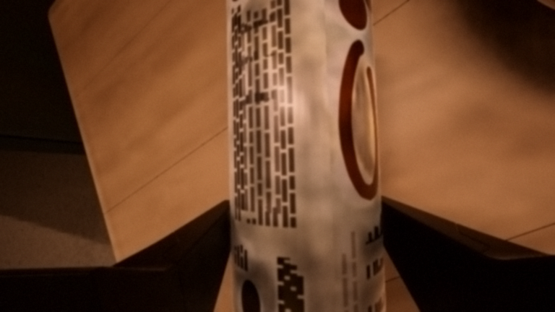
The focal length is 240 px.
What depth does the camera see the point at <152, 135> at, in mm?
It's about 238 millimeters away.
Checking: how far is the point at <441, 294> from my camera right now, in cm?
6.9 centimeters.
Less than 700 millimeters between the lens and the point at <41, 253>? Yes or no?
No
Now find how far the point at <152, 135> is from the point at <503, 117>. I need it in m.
0.272 meters
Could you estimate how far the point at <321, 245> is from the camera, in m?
It's roughly 0.075 meters from the lens.
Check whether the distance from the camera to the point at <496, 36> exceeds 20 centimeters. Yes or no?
No
